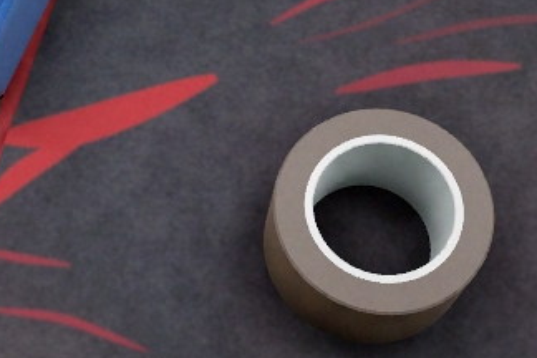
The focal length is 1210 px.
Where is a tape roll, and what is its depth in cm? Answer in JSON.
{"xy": [357, 138], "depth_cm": 27.4}
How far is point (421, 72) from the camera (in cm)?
30.8
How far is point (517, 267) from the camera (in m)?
0.291
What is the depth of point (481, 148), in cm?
30.1
